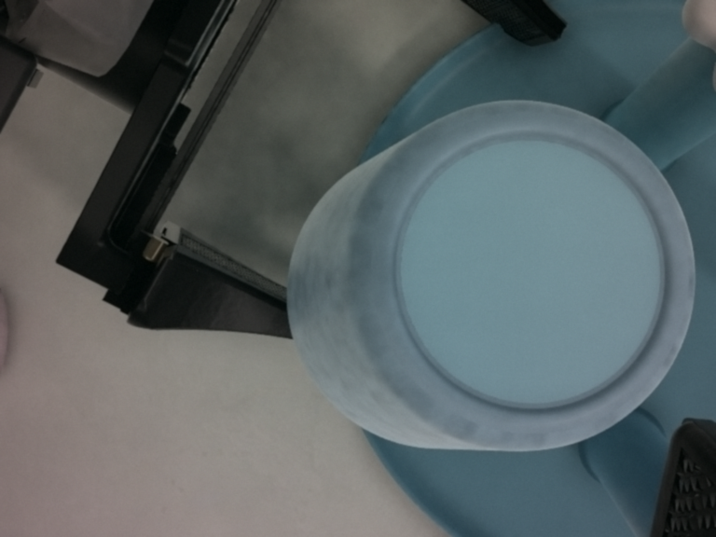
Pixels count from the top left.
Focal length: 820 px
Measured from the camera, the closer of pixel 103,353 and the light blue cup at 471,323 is the light blue cup at 471,323.
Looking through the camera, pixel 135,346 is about 0.278 meters away.
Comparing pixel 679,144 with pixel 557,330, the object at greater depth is pixel 679,144.
